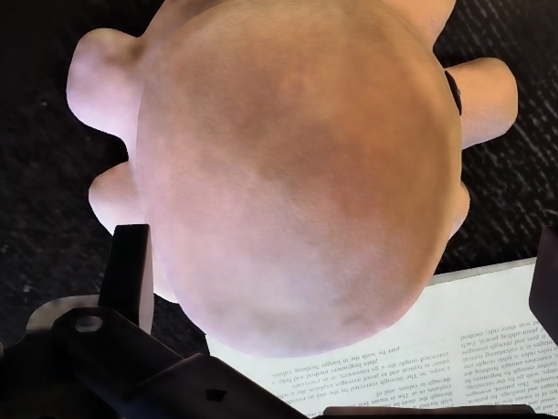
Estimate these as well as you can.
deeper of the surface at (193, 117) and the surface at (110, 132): the surface at (110, 132)
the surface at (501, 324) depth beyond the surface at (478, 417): 23.8cm
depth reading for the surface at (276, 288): 20.4cm
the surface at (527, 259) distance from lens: 32.8cm
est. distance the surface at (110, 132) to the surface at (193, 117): 7.7cm
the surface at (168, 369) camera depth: 9.7cm
